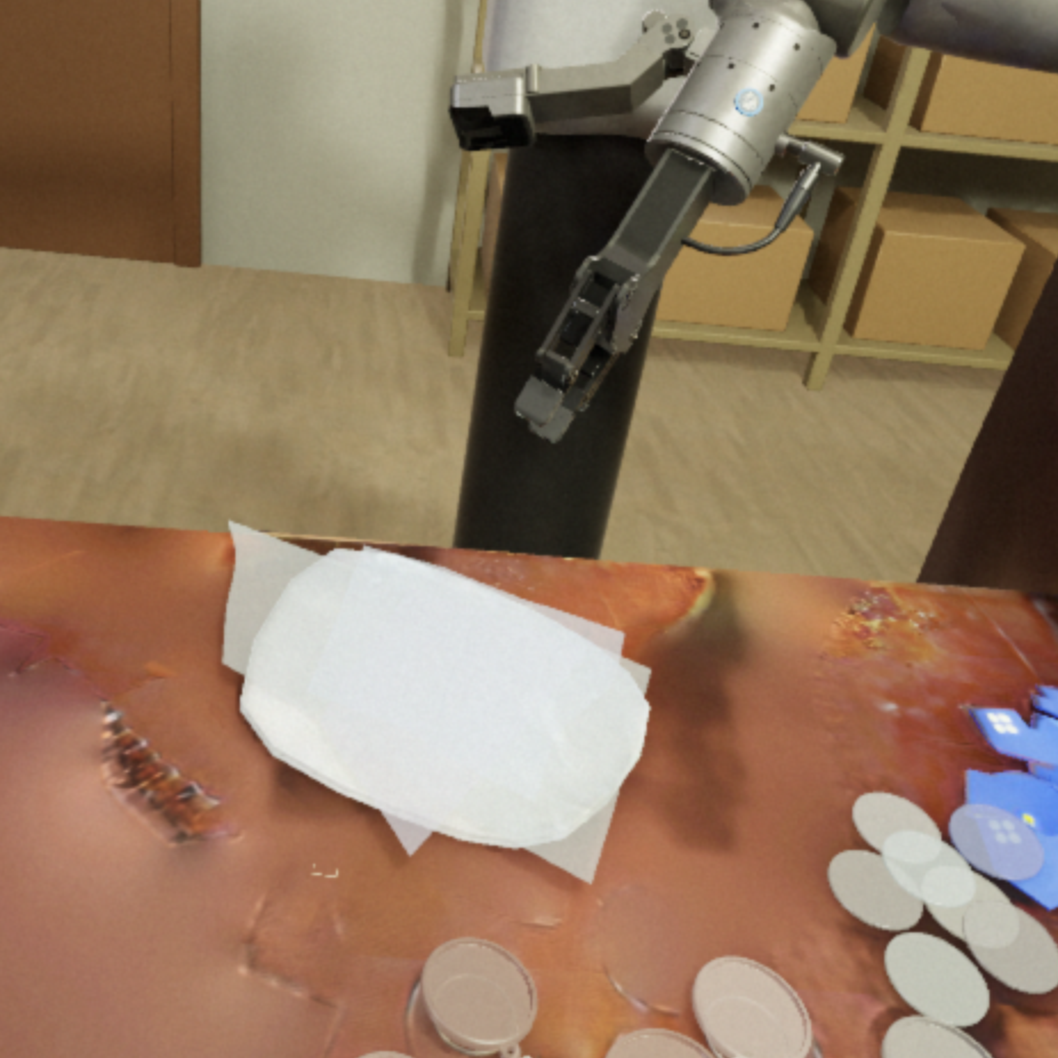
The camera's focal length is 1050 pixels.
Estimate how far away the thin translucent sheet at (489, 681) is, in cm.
50.9
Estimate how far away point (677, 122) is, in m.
0.511
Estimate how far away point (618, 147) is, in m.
0.690
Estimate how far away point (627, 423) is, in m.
0.827
